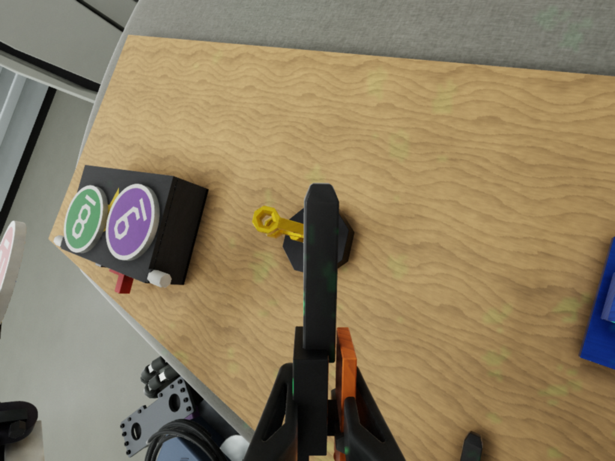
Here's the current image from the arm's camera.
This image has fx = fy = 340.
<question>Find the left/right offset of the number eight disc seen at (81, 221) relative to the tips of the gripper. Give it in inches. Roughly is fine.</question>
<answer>left 8 inches</answer>
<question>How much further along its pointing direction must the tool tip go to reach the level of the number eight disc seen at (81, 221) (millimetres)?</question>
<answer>217 millimetres</answer>
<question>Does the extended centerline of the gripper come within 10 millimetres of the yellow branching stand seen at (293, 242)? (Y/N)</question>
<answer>N</answer>
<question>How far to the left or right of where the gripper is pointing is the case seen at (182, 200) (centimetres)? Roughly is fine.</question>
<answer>left 10 centimetres</answer>
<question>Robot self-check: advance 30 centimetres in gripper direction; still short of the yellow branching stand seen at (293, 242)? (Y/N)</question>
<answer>N</answer>
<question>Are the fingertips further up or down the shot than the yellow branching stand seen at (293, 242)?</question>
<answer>down</answer>
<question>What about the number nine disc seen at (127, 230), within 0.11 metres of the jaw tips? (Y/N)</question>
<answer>N</answer>
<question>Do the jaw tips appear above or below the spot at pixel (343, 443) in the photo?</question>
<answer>above</answer>
